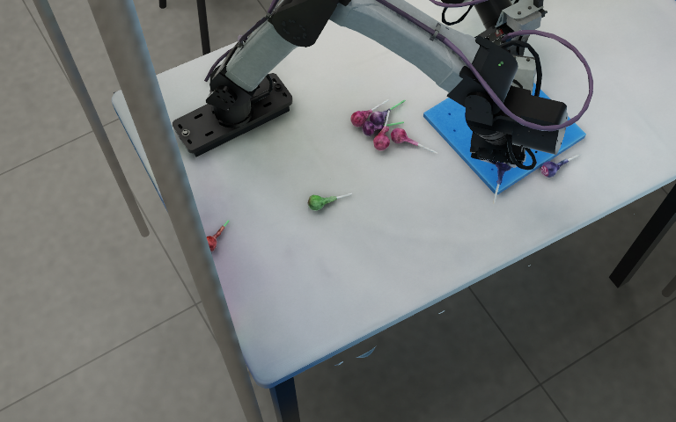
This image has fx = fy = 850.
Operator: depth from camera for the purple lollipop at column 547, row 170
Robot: Around 1.38 m.
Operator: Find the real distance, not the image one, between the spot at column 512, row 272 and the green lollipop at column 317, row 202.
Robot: Around 0.92 m.
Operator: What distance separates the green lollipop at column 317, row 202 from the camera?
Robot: Around 1.35 m.
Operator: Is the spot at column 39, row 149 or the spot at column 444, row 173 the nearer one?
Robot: The spot at column 444, row 173.
